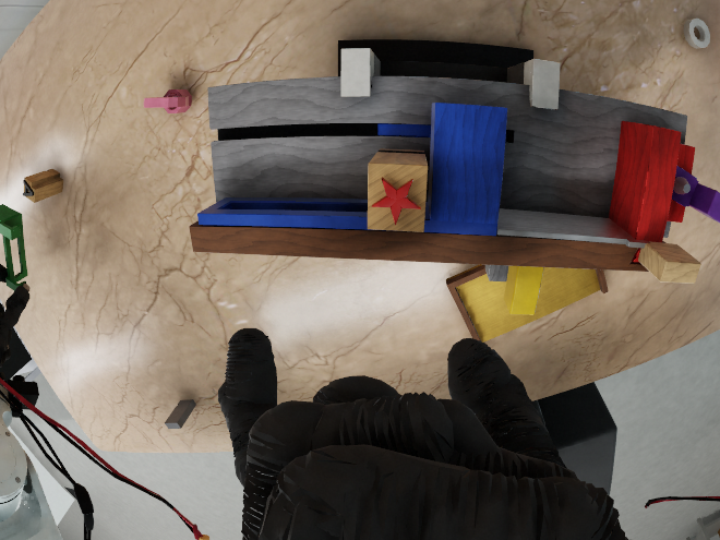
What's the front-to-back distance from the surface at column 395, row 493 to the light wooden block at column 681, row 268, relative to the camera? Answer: 3.7 in
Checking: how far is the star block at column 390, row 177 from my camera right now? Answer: 5.5 in
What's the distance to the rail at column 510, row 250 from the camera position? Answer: 6.4 in
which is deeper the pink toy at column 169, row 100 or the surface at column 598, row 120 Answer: the pink toy at column 169, row 100
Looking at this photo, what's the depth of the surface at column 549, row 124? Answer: 6.5 in
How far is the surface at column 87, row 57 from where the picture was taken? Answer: 12.3 in
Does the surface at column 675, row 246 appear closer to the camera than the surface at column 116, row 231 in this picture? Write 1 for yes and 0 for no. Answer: 1
